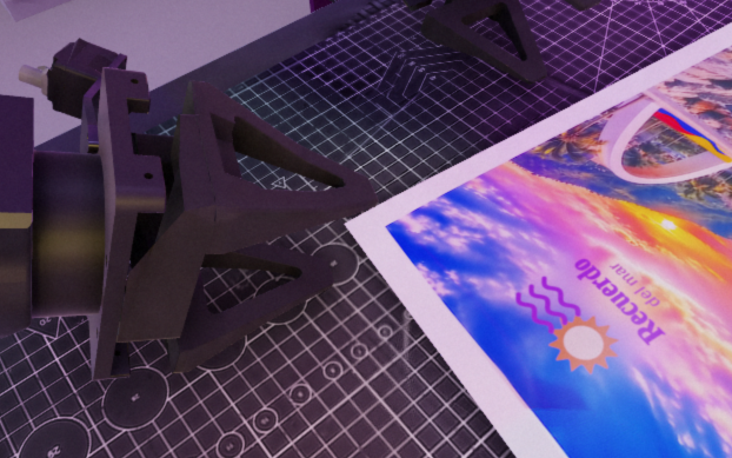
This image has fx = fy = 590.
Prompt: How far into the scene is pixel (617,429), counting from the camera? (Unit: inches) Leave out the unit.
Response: 8.5

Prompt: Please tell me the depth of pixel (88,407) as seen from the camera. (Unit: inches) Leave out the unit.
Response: 10.0

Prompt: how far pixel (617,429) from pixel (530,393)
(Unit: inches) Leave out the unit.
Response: 1.3

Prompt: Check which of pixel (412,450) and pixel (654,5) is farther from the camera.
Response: pixel (654,5)

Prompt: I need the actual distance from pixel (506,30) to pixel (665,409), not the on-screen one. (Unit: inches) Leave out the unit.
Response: 10.0

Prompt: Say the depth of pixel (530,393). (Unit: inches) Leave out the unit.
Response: 9.0

